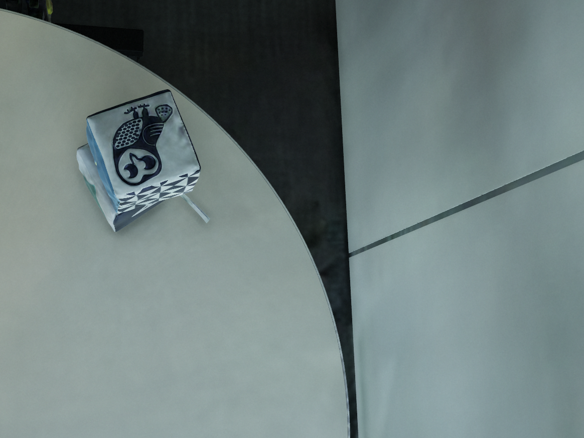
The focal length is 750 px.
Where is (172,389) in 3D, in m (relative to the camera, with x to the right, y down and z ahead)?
(-0.126, 0.179, 0.788)

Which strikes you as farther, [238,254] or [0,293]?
[238,254]

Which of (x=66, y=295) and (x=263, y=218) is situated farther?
(x=263, y=218)

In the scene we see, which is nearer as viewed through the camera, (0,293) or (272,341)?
(0,293)

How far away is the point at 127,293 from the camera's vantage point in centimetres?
79.4

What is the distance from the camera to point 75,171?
80.3 cm

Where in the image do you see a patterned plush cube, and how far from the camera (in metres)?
[135,157], 0.655 metres

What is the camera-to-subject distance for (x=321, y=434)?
2.676 feet

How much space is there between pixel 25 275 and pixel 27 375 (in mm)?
102

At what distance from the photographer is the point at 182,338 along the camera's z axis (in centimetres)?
79.9

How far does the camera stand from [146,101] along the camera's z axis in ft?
2.199

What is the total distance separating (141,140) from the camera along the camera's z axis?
0.659 m

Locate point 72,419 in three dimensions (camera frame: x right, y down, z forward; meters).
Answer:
(-0.223, 0.203, 0.760)

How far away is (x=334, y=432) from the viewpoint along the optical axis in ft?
2.688

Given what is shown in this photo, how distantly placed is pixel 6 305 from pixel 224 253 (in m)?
0.230

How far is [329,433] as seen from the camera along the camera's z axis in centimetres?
81.8

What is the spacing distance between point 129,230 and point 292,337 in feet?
0.695

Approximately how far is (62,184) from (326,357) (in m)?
0.342
